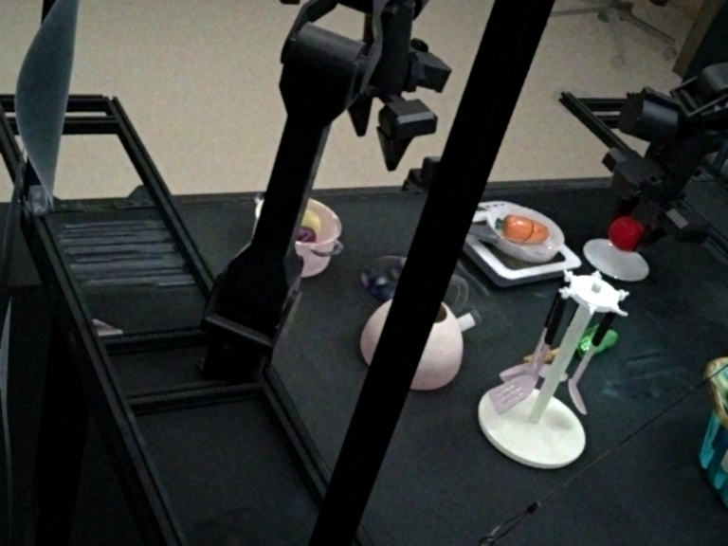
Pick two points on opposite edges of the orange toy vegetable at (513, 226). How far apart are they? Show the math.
Actual size ≈ 5.4 cm
Opposite edges: (494, 224), (533, 230)
Size in the image = √((533 − 494)² + (230 − 224)²) = 39 px
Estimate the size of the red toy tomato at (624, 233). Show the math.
Actual size ≈ 5.0 cm
Opposite edges: (616, 249), (632, 218)
Size in the image = √((632 − 616)² + (249 − 218)²) = 35 px
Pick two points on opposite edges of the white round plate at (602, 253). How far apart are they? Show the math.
Actual size ≈ 9.9 cm
Opposite edges: (584, 246), (647, 275)
Size in the image = √((647 − 584)² + (275 − 246)²) = 69 px
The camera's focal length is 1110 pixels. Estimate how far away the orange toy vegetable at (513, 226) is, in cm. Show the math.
Depth = focal length × actual size / size in the image = 1110 × 5.4 / 39 = 153.7 cm
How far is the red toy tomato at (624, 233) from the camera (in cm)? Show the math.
Depth = focal length × actual size / size in the image = 1110 × 5.0 / 35 = 158.6 cm
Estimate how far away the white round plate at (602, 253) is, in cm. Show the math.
Depth = focal length × actual size / size in the image = 1110 × 9.9 / 69 = 159.3 cm
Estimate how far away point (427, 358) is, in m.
1.264
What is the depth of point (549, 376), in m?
1.230
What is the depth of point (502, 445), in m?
1.232
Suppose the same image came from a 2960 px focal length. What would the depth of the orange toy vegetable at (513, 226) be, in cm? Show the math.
Depth = focal length × actual size / size in the image = 2960 × 5.4 / 39 = 409.8 cm
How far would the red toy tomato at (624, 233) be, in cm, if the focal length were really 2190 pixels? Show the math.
Depth = focal length × actual size / size in the image = 2190 × 5.0 / 35 = 312.9 cm
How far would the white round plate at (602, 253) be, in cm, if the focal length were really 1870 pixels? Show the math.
Depth = focal length × actual size / size in the image = 1870 × 9.9 / 69 = 268.3 cm
